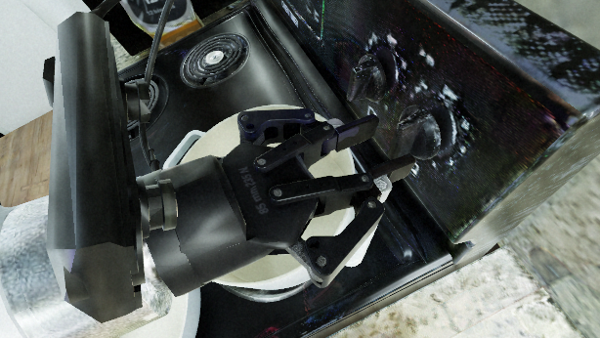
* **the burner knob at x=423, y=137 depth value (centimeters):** 21.9
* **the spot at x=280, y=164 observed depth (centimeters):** 20.4
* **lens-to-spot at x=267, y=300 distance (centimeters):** 41.7
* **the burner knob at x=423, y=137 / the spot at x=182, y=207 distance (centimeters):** 16.9
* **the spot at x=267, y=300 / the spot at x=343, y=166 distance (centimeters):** 21.4
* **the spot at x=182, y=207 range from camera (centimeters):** 15.6
